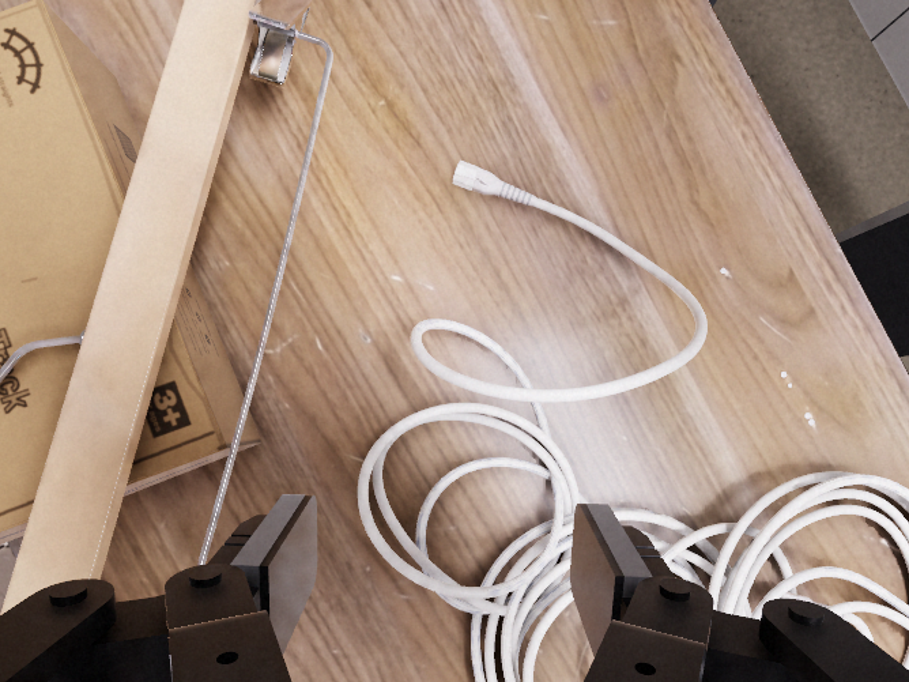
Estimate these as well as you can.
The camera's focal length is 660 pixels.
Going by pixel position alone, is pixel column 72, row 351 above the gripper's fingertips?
Yes.
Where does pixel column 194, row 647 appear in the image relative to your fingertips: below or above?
In the image, pixel column 194, row 647 is below the fingertips.
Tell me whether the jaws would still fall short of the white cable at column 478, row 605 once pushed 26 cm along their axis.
no
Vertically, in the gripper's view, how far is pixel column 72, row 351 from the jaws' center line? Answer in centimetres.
You need 2.3 cm up.
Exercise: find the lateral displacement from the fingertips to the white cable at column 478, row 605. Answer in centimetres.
About 1.2 cm right.
